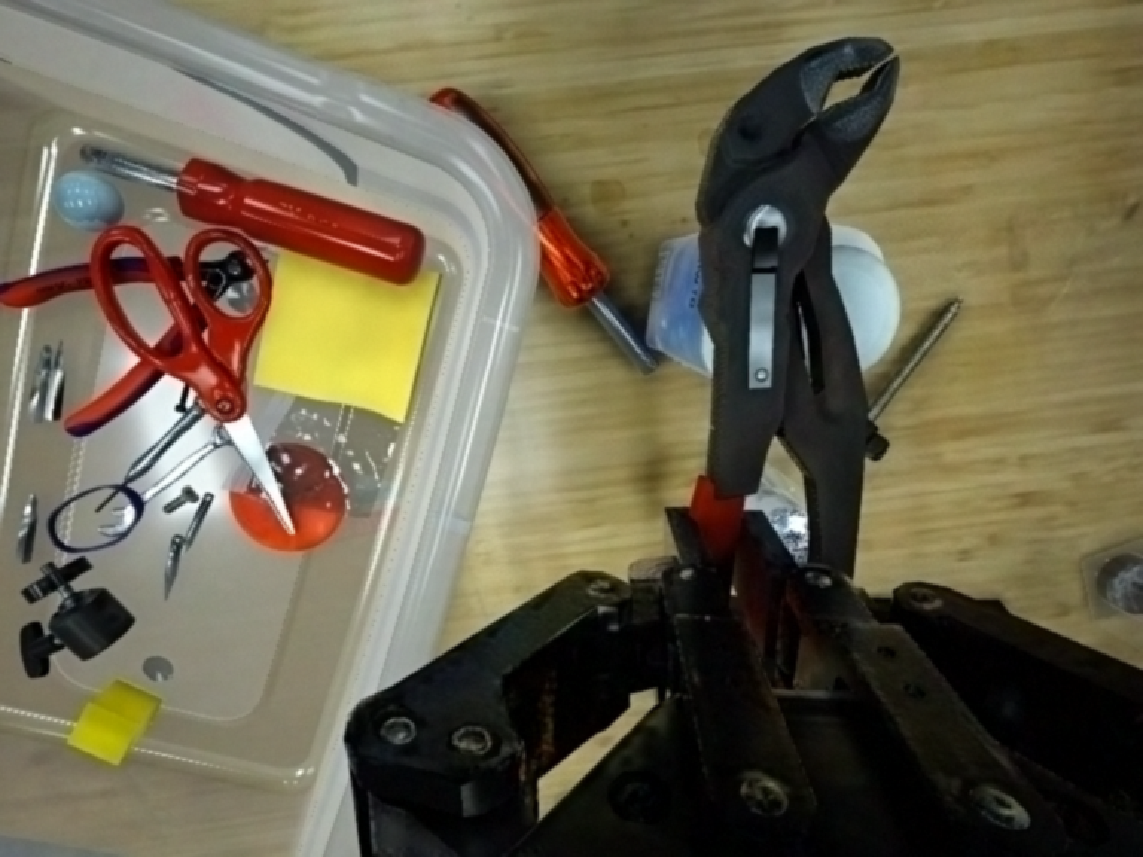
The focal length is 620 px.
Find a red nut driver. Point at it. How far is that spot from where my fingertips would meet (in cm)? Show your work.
Where the fingertips would meet: pixel (710, 544), depth ≈ 17.0 cm
Red nut driver: pixel (319, 225), depth ≈ 27.1 cm
Ahead = object depth - fingertip depth = 27.1 - 17.0 = 10.1 cm
Right of the fingertips ≈ -14.9 cm
Down from the fingertips ≈ -12.1 cm
Straight-line distance = √(ahead² + right² + down²) = √(10.1² + (-14.9)² + (-12.1)²) = 21.7 cm
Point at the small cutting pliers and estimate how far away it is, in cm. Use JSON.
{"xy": [128, 384], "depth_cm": 30.1}
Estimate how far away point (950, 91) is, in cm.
30.9
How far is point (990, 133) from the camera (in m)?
0.315
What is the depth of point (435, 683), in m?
0.092
